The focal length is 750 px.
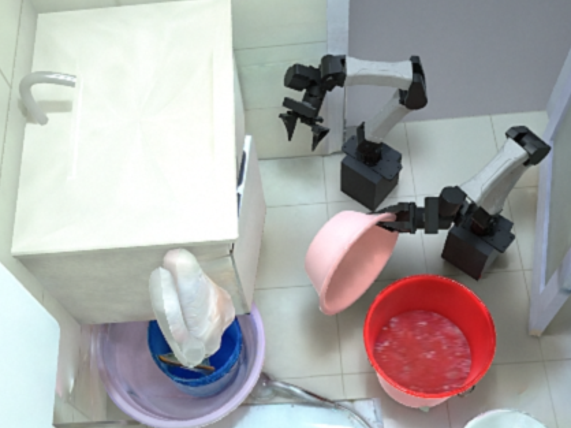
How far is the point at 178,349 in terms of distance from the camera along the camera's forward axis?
174.9 cm

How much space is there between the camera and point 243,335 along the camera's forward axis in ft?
7.622

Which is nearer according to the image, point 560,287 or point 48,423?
point 48,423

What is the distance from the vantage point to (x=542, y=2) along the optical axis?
292.5cm

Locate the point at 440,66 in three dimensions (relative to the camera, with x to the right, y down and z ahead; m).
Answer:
(0.573, -0.544, 2.810)

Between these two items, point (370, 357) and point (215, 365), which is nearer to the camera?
point (370, 357)

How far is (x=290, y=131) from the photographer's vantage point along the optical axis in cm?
216.8

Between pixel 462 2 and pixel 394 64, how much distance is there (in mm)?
1080

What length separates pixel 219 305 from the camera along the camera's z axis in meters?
1.810

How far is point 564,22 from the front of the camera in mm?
2871

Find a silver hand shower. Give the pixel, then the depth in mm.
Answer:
[265, 390], 2221 mm

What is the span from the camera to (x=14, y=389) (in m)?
1.207

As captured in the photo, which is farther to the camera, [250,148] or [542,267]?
[542,267]

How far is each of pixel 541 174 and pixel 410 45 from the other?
719 millimetres

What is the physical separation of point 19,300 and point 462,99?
1.915 metres

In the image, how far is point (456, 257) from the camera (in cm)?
236.9

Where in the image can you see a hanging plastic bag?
(198,306)

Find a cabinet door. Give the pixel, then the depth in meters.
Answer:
(249, 246), 1.941 meters

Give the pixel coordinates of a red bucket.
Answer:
(439, 335)

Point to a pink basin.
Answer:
(331, 260)

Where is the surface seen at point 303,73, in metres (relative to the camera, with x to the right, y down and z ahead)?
(0.049, -0.377, 2.031)

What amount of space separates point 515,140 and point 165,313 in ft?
3.267
